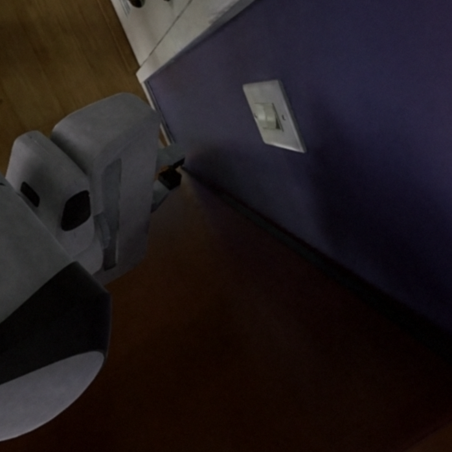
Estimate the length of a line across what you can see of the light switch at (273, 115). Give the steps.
Physical span ~ 7.8 cm
Edge pixels: (261, 81), (286, 148)
Span in pixels = sqrt((286 - 261)**2 + (148 - 81)**2) = 72 px
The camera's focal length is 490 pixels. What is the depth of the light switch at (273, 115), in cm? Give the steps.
Depth = focal length * physical span / span in pixels = 490 * 7.8 / 72 = 53.1 cm
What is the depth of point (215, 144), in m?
0.984
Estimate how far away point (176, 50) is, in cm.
81.9
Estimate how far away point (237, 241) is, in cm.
75.6
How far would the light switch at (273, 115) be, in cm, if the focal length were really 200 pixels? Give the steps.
Depth = focal length * physical span / span in pixels = 200 * 7.8 / 72 = 21.7 cm
